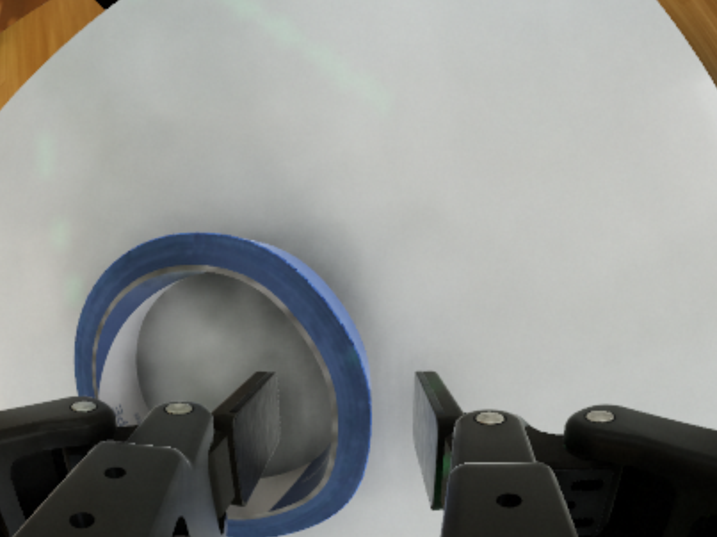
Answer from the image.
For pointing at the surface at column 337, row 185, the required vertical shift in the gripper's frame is up.
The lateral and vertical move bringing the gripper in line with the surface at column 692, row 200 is 14.6 centimetres to the right and 6.5 centimetres up.
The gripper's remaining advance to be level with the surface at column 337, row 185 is 1.4 centimetres.
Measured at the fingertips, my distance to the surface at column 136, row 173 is 10.8 centimetres.
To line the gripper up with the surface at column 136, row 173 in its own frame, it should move 7.9 centimetres to the left and 7.2 centimetres up.
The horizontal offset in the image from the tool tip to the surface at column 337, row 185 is 0.3 centimetres to the left.
